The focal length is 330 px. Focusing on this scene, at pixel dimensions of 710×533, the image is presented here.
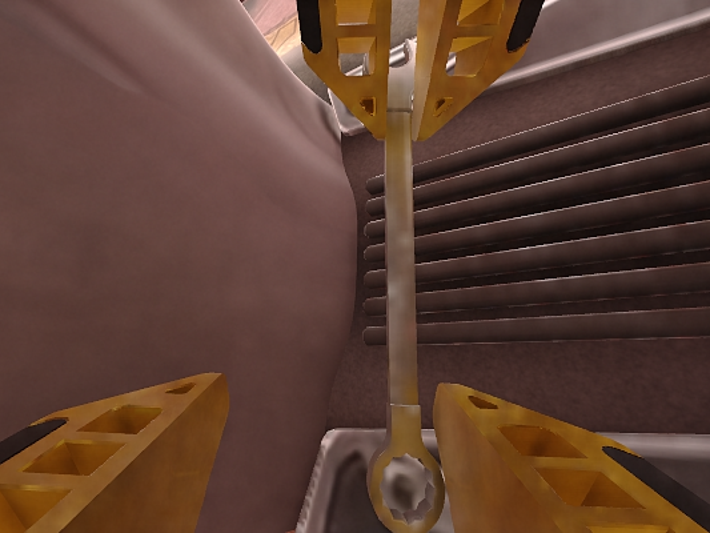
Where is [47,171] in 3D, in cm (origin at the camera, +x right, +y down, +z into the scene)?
(-12.0, -3.7, 11.8)

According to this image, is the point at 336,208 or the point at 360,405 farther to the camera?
the point at 336,208

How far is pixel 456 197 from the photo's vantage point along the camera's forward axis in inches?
9.32

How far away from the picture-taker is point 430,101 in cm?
10.8

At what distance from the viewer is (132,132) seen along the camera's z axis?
0.149m

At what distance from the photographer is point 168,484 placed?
2.43 inches

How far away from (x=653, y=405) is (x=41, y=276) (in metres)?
0.259

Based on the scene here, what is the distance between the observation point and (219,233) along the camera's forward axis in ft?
0.585

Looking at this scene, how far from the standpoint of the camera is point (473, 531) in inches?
2.72

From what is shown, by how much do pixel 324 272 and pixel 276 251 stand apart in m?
0.040

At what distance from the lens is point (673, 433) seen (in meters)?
0.152

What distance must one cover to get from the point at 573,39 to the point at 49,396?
345 mm

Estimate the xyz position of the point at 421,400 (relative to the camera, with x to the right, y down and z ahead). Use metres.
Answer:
(0.038, 0.080, 0.201)

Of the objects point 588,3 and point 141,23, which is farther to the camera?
point 588,3

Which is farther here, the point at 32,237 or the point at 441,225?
the point at 441,225

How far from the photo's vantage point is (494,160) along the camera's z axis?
229mm

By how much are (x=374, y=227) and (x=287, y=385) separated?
0.412 ft
